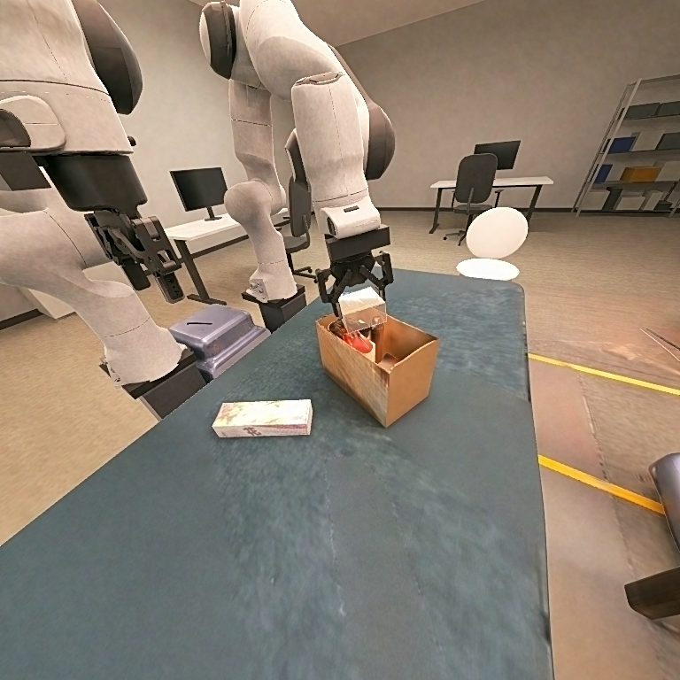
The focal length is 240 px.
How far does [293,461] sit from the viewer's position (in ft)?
1.47

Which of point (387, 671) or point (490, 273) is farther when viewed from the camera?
point (490, 273)

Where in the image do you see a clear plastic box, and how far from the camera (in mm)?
(355,319), 458 mm

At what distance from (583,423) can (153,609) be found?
5.839ft

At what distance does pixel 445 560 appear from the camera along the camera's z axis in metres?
0.33

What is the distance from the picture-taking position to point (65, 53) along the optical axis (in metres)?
0.21

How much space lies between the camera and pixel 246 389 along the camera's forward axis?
604 millimetres

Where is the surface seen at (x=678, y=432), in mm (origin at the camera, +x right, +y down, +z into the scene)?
(1660, 453, 1186)

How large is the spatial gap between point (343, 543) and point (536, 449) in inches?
14.55

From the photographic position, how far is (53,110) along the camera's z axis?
0.21 metres

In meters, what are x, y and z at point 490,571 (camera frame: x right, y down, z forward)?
(0.196, 0.300, 0.314)

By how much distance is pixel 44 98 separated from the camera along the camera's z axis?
204mm

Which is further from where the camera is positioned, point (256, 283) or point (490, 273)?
point (490, 273)

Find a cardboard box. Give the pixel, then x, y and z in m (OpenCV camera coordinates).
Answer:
[376,386], at (0.068, 0.086, 0.447)

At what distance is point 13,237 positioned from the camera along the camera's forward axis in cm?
39.9

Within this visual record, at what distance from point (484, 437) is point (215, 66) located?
3.096ft

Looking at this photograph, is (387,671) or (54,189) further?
(54,189)

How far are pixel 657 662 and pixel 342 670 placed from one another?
1.12 meters

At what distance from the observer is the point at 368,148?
1.268 ft
